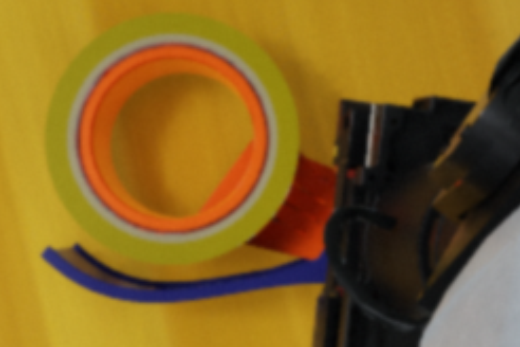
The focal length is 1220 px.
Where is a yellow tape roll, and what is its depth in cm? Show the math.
Pixel: (79, 77)
Opposite edges: (44, 138), (299, 138)
Size in pixels = 299 − 44 = 255 px
Real size ≈ 9.9 cm
Distance = focal length × real size / size in pixels = 1220 × 9.9 / 255 = 47.4 cm
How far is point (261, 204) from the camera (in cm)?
48.0
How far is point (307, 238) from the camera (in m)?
0.528
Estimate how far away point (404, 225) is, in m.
0.388
